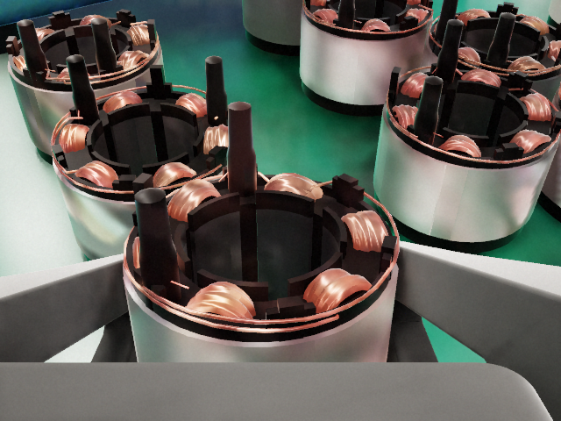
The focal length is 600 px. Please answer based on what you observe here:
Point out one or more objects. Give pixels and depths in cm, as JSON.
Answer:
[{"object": "stator", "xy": [252, 277], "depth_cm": 13.1}]

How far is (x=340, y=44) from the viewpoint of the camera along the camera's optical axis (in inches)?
8.33

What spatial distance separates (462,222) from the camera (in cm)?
16.6

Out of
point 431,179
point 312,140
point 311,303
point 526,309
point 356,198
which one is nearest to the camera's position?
point 526,309

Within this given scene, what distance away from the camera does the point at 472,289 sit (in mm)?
70

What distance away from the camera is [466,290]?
0.072 metres

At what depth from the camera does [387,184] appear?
0.176m

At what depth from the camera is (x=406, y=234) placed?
179mm

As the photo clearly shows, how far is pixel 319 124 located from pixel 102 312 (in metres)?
0.146

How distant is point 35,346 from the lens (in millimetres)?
73

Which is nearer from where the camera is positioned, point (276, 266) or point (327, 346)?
point (327, 346)

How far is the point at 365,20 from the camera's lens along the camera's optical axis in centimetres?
21.3

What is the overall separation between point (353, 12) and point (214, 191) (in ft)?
0.375

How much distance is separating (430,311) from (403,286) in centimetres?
1.5

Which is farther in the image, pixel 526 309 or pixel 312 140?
pixel 312 140

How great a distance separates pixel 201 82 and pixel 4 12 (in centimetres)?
8.3

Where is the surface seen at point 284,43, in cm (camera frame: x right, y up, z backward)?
(0.2, 7.2, -26.1)

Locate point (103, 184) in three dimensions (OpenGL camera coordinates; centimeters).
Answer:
(-4.2, 0.6, -14.4)
